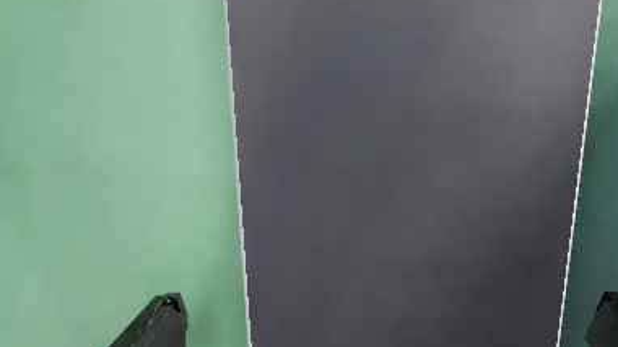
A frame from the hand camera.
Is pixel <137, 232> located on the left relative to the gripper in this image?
Yes.
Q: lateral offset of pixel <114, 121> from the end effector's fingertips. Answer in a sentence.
In the left-right direction, pixel <114, 121> is displaced from the claw by 6.4 centimetres to the left.
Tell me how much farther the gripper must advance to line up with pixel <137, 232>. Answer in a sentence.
Moving straight along its axis, the tool tip reaches the level of pixel <137, 232> after 2.3 centimetres.
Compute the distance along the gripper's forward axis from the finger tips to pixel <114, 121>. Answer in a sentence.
The forward offset of pixel <114, 121> from the gripper's fingertips along the gripper's axis is 3.5 centimetres.
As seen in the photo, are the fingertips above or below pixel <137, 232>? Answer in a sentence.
In the photo, the fingertips are below pixel <137, 232>.
